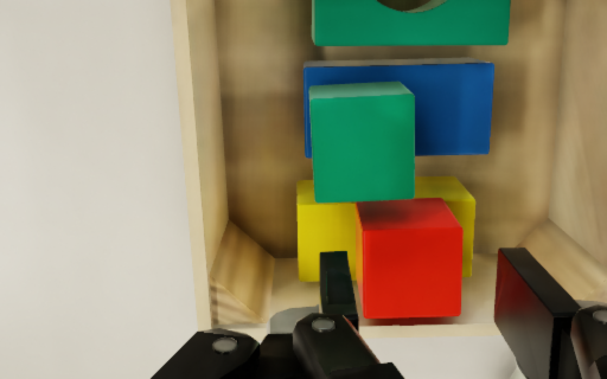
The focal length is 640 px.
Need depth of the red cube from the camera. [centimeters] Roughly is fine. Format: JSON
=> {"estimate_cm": 19}
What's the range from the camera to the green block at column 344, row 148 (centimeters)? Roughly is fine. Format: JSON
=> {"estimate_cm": 18}
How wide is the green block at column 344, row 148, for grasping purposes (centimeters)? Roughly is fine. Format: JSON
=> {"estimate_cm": 3}
